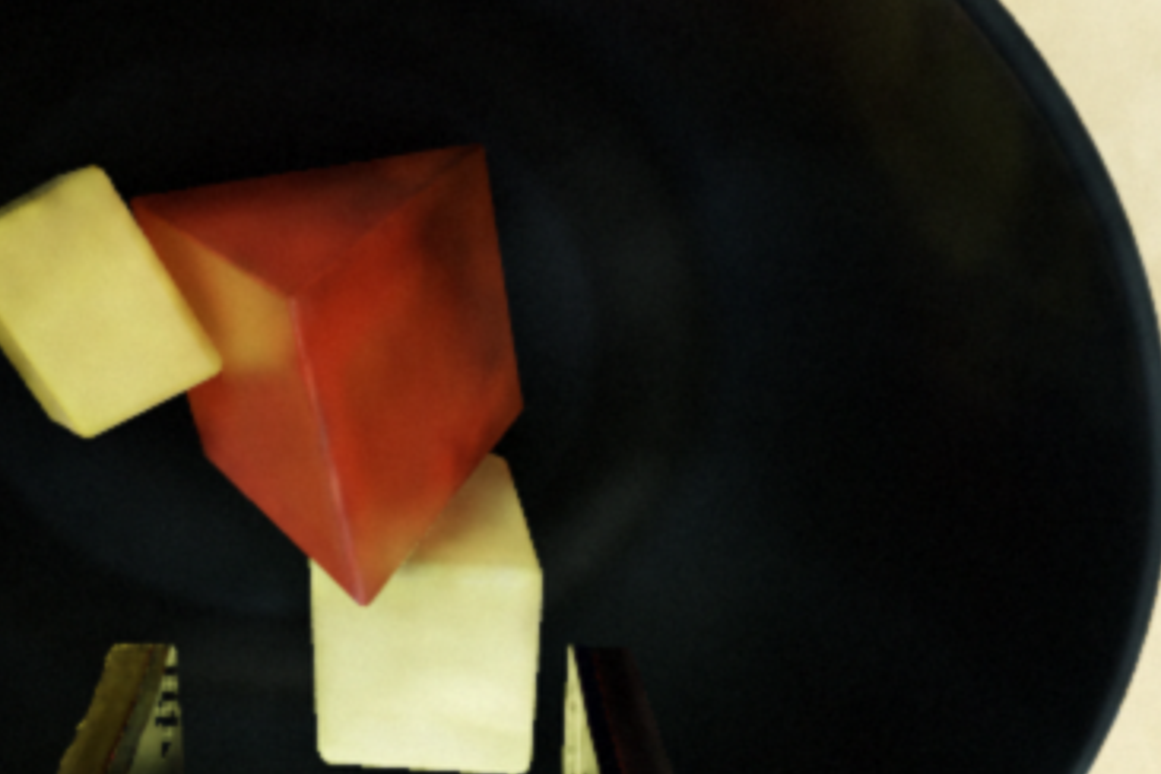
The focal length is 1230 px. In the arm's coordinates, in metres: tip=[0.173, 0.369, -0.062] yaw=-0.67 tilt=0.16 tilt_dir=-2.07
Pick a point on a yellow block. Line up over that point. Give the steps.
Yellow block: at (131, 341)
Spot straight below the gripper: (373, 629)
Gap right in the picture ≈ -0.028 m
Gap up in the picture ≈ 0.037 m
Picture right, in the arm's axes = (cos(yaw), sin(yaw)) = (cos(-0.67), sin(-0.67)) = (0.784, -0.621)
Picture up, in the arm's axes = (-sin(yaw), cos(yaw)) = (0.621, 0.784)
Move = gap right · picture right + gap up · picture up = -0.028 · (0.784, -0.621) + 0.037 · (0.621, 0.784) = (0.001, 0.046) m
New position = tip + move = (0.173, 0.369) + (0.001, 0.046) = (0.174, 0.415) m
Distance to move = √(0.001² + 0.046²) = 0.046 m
Already lined up (within 0.02 m)? 0.046 ≥ 0.02, so no
